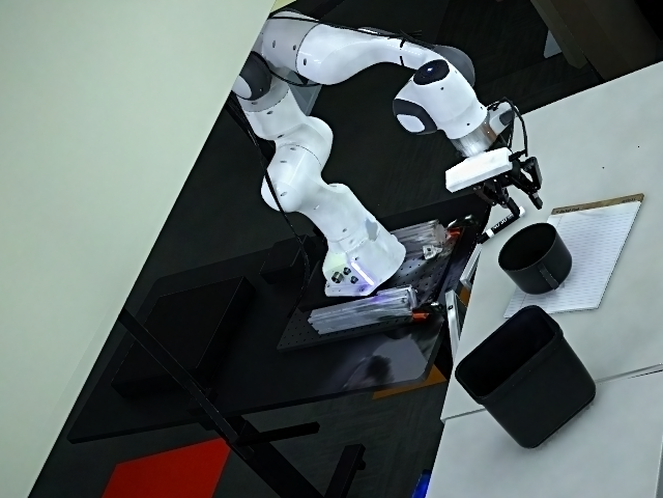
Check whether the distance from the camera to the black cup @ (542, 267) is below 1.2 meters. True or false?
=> false
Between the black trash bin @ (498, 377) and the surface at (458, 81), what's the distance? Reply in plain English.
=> It's about 0.53 meters.
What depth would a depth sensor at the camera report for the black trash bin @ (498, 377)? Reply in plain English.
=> It's about 2.42 meters away.
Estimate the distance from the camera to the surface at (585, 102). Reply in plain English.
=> 3.09 meters.
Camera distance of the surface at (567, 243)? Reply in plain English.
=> 2.74 meters, roughly.
